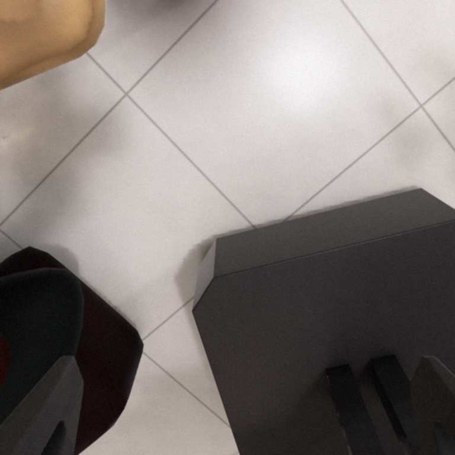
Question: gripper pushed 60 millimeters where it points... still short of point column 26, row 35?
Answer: yes

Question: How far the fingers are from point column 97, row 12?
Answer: 139 millimeters

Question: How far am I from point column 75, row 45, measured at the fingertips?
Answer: 133 millimeters

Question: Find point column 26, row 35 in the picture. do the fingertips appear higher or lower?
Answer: lower

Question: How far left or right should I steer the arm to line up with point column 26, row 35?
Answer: 77 millimeters left

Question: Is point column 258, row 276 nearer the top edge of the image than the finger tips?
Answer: yes

